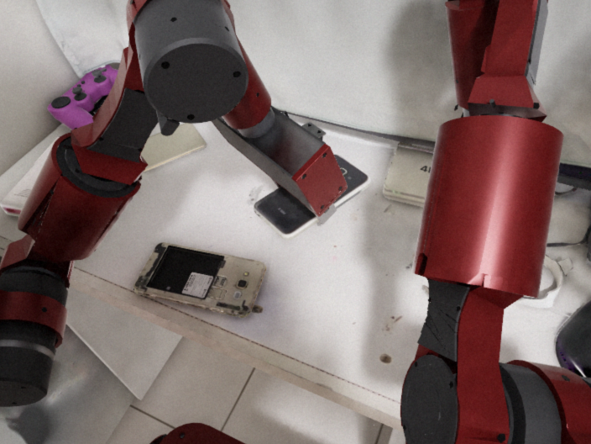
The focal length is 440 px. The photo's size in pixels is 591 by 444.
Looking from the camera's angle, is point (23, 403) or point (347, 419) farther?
point (347, 419)

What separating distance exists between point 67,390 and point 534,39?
108.6cm

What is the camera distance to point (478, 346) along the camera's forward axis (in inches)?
9.90

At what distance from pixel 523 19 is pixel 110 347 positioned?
1.060 metres

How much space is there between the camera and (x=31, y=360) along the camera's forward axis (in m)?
0.372

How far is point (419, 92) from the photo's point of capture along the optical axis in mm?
559

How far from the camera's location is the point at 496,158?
24.3 cm

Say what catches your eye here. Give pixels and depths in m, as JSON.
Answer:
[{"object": "open phone", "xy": [217, 288], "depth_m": 0.530}, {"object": "dark cable", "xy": [556, 244], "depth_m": 0.551}, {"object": "white plastic ring", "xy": [557, 272], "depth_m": 0.518}]

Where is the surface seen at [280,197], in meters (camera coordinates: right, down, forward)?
(-0.018, -0.031, 0.552)

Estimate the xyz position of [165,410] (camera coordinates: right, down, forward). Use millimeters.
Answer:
(-363, 528, 1234)

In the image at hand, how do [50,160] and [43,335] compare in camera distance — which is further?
[43,335]

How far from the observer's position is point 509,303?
0.831ft

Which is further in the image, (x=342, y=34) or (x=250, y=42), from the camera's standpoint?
(x=250, y=42)

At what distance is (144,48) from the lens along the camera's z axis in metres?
0.241

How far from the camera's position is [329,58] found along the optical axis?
580 millimetres

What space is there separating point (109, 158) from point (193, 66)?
13.3cm

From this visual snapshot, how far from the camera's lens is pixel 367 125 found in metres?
0.634

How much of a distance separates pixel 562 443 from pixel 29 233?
412 millimetres
